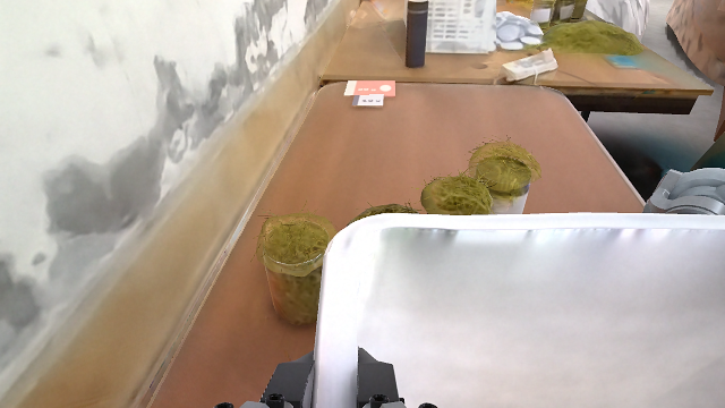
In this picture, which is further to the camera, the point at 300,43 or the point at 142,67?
the point at 300,43

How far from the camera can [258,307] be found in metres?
0.56

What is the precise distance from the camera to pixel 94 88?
0.41 m

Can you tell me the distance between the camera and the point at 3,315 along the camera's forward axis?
32.7 centimetres

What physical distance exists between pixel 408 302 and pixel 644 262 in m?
0.14

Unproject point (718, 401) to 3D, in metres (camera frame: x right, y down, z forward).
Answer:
(0.292, 0.162, 0.335)

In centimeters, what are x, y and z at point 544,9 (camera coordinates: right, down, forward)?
(75.6, -80.8, 169.7)

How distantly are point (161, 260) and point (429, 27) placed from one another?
1262 mm

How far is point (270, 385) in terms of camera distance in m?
0.13

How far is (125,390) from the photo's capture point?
47.0 cm

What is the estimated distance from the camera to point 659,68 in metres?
1.34

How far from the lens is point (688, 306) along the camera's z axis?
257 mm

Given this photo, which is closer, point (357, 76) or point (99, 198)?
point (99, 198)

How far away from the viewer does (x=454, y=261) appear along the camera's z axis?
0.749 feet

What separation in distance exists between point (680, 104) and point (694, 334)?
1285 mm

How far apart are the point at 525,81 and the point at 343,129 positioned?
23.99 inches
